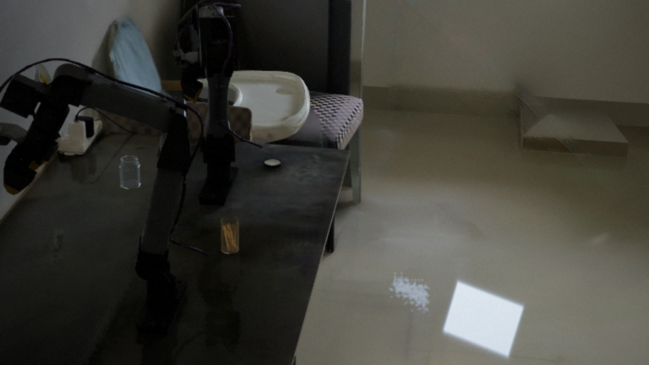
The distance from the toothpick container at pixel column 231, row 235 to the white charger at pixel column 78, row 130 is 0.7 meters.
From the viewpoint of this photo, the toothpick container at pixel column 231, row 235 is 2.9 meters away.
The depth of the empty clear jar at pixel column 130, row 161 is 3.2 meters.
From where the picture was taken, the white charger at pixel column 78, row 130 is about 3.4 meters away.
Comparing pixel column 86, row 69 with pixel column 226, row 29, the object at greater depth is pixel column 226, row 29.
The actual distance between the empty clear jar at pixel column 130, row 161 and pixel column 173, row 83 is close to 0.9 meters.
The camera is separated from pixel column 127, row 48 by 3.9 meters.
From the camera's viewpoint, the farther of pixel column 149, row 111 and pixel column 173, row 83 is pixel column 173, row 83.
